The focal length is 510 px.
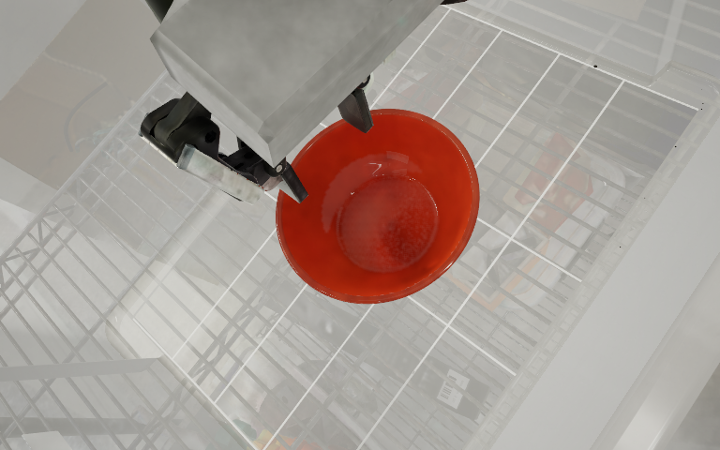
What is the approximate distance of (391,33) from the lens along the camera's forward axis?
12.6cm

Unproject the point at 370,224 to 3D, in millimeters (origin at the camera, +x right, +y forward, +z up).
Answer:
(9, 442, 0)

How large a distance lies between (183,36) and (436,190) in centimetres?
33.2

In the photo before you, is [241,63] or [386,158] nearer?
[241,63]

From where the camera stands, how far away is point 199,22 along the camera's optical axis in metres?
0.12

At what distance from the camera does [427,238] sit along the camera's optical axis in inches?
16.68

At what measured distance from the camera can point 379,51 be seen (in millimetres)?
128

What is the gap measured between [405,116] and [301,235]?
5.04 inches

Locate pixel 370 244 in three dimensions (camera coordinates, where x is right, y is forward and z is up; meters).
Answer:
(0.009, 0.436, -0.016)

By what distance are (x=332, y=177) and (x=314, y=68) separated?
33.4cm

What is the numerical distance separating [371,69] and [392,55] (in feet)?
0.51

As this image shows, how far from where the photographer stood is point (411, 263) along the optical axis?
419 millimetres

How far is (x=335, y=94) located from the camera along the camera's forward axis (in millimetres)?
125

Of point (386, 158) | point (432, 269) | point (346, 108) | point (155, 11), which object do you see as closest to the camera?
point (155, 11)

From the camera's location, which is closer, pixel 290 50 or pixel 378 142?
pixel 290 50

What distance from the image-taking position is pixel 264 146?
0.384 feet

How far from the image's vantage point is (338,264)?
426 mm
